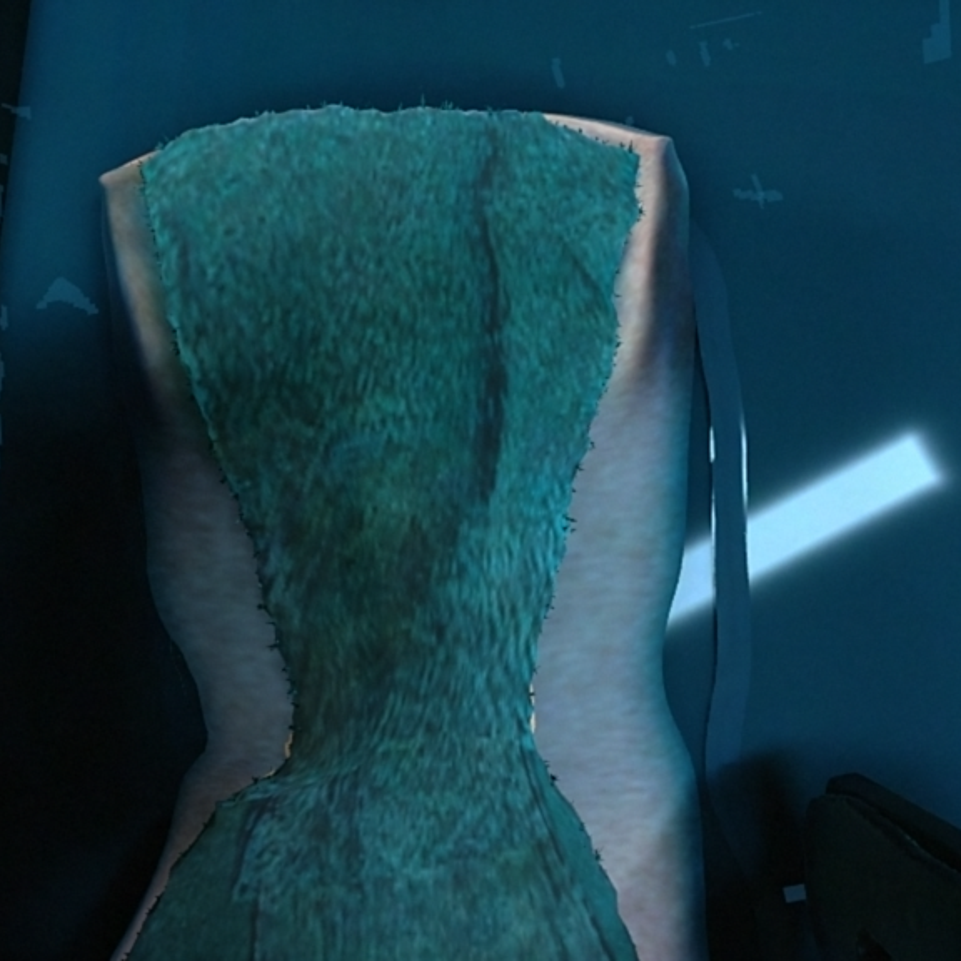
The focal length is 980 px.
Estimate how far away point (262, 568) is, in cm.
9.3
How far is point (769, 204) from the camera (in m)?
0.107
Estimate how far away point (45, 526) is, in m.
0.105
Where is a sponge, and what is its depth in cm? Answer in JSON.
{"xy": [379, 754], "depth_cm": 9.1}
